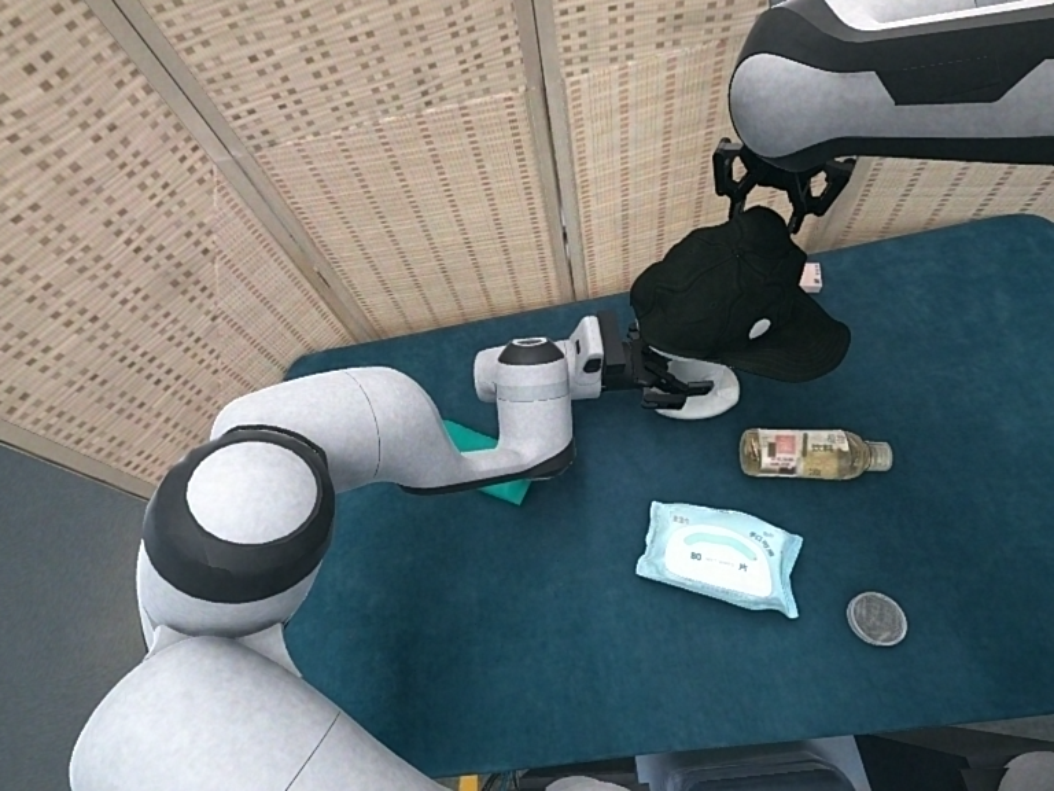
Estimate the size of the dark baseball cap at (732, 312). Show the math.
Real span ≈ 19.3 cm
Edges: (687, 233), (771, 378)
Span in pixels = sqrt((771 - 687)^2 + (378 - 233)^2) = 168 px
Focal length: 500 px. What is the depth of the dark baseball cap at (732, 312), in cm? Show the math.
Distance from the camera = focal length * real span / span in pixels = 500 * 19.3 / 168 = 57.4 cm
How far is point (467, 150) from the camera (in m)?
0.837
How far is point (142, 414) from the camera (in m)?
0.819
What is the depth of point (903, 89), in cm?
25.0
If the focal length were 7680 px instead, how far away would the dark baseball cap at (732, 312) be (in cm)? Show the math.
Distance from the camera = focal length * real span / span in pixels = 7680 * 19.3 / 168 = 882.3 cm
